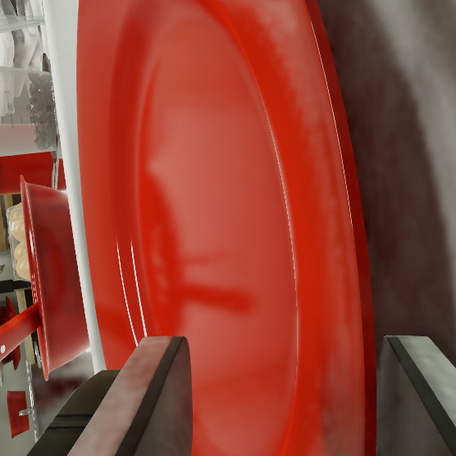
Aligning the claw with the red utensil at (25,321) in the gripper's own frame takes 16 centimeters to the left and 7 centimeters down.
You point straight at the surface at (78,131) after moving 11 centimeters to the left and 4 centimeters up.
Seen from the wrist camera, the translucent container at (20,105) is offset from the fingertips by 21 centimeters to the left.
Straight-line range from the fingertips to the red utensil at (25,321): 27 centimeters.
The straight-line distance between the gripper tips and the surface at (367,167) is 5 centimeters.
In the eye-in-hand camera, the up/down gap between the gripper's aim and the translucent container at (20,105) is 7 centimeters up.
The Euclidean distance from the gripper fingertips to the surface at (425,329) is 3 centimeters.
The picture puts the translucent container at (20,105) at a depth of 38 centimeters.
